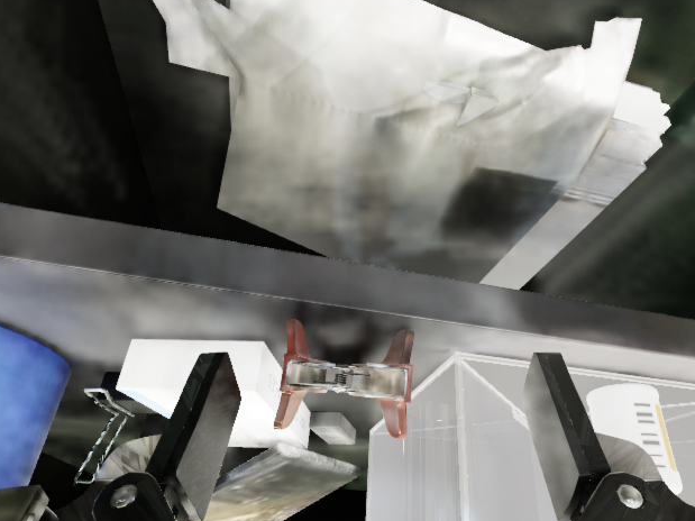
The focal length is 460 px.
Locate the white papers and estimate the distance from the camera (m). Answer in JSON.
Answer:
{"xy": [343, 136], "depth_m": 0.475}

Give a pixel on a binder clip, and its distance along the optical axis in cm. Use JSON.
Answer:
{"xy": [117, 402], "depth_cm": 22.3}

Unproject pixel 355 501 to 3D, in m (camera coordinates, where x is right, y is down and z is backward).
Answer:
(0.013, 0.339, -0.622)

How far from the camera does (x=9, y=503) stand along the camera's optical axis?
0.088 m

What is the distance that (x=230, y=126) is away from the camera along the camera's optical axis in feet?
1.847

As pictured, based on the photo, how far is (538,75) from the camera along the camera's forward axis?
41.0cm

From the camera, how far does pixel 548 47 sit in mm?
441

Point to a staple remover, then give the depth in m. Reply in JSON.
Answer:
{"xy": [377, 377], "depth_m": 0.171}

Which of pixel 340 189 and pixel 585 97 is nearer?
pixel 585 97

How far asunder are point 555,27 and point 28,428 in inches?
19.16

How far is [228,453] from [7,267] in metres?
0.181

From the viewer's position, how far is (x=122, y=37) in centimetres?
48.4

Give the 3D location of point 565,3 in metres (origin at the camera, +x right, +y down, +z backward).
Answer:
(0.195, -0.227, -0.407)

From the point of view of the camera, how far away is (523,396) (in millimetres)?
128

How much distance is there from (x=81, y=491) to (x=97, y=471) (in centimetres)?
41.8

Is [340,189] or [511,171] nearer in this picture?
[511,171]

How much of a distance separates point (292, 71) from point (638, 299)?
1.403 feet

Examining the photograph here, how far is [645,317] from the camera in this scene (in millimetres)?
177

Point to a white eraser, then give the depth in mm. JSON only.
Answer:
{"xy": [323, 422], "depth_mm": 265}

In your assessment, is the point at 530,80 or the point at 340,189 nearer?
the point at 530,80

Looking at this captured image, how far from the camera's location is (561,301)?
17.4 cm
